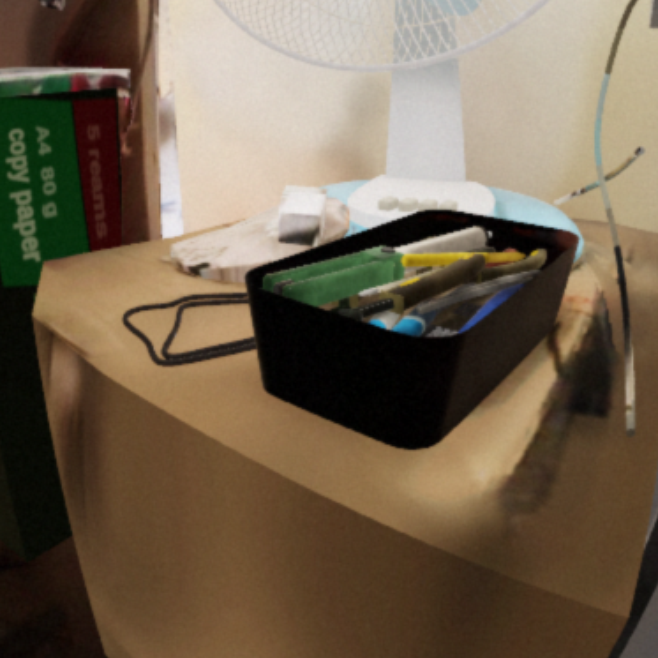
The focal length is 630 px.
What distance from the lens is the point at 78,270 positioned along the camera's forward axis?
0.450 meters

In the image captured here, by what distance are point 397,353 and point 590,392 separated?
0.130 metres

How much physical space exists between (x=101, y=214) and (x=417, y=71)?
330 mm

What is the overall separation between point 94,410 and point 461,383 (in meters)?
0.202

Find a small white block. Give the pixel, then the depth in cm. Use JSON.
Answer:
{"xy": [295, 201], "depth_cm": 40.4}

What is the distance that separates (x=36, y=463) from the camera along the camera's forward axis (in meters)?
0.586

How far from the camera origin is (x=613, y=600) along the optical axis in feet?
0.624

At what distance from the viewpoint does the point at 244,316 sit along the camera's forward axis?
1.296ft

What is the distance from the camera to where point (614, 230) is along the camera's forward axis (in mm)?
414

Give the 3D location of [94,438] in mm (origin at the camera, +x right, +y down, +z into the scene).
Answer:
(-136, 69, 356)

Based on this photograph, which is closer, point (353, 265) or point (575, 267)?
point (353, 265)

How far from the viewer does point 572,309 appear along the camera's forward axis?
0.415 meters

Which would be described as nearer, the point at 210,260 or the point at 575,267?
the point at 210,260

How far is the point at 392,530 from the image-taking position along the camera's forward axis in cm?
23.0

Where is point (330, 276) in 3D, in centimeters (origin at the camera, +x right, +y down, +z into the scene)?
(0.1, -2.5, 30.0)

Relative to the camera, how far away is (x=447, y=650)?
236 millimetres

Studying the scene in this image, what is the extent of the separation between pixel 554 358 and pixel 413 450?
0.409 feet

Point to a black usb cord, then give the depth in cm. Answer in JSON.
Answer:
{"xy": [209, 355], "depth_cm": 34.0}
